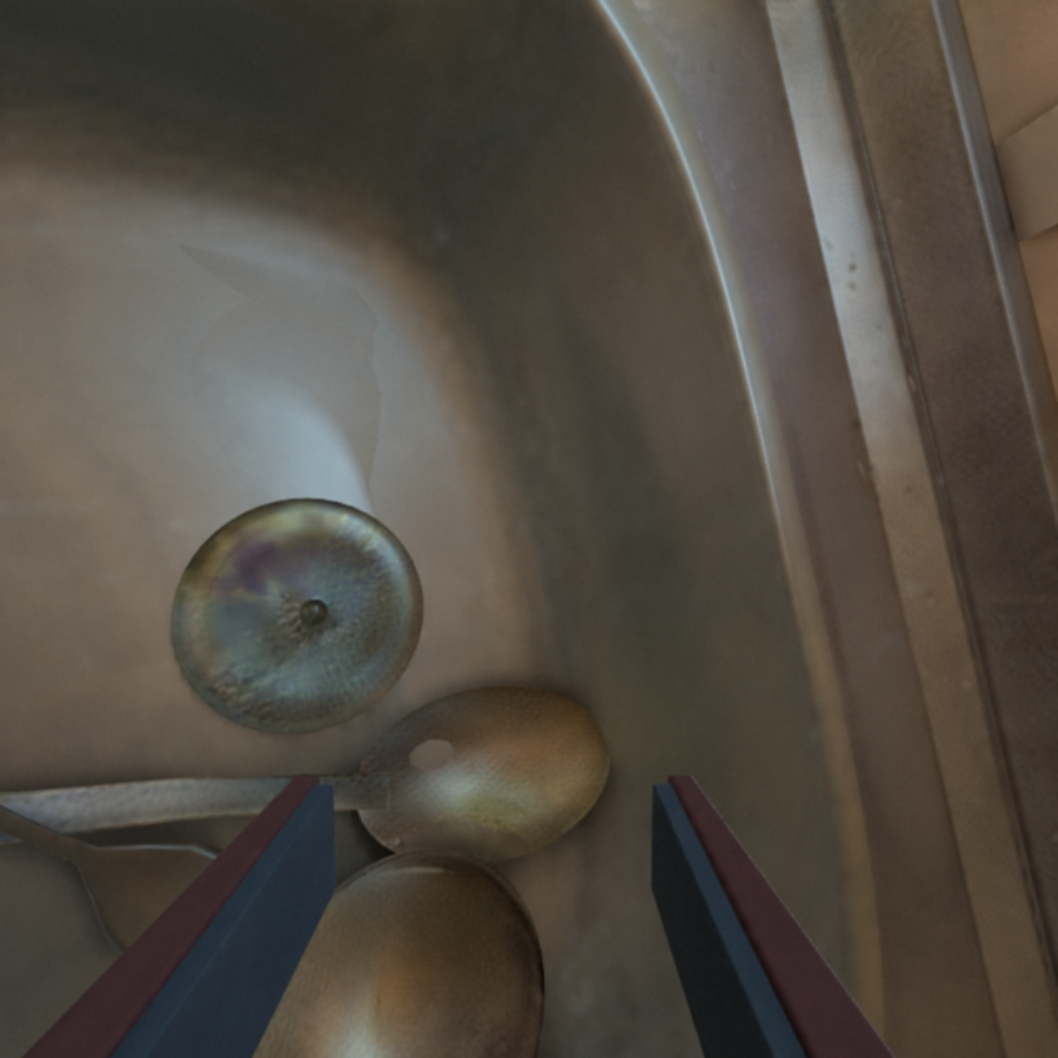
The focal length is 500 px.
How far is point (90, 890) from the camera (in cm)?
14.2
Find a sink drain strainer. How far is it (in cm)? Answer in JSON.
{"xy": [313, 580], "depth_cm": 18.7}
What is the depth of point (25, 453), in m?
0.15
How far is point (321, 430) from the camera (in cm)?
19.9
